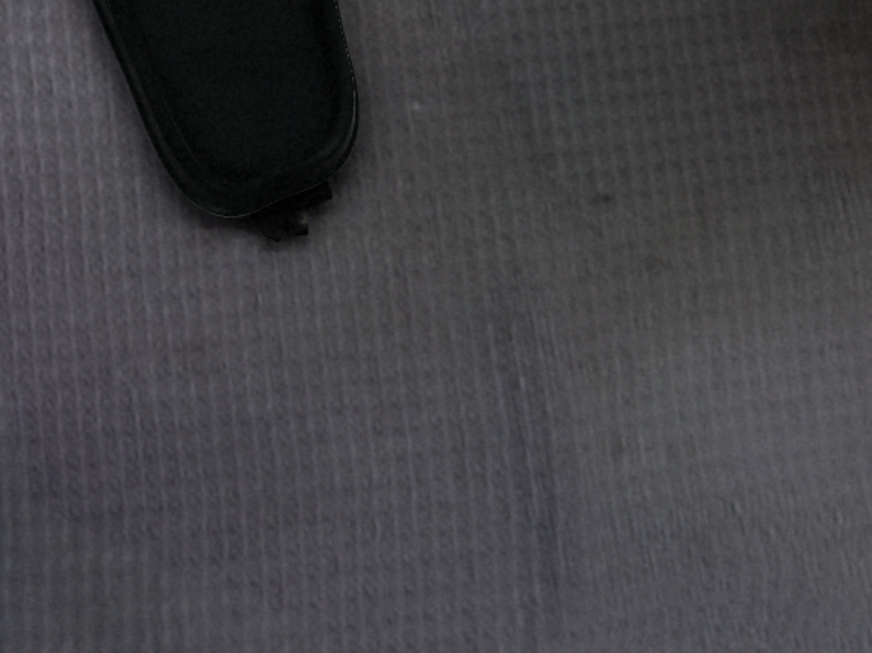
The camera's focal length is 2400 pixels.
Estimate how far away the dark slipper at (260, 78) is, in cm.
101.0
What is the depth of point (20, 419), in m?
0.980
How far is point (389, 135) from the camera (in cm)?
103.2
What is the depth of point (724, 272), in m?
1.032
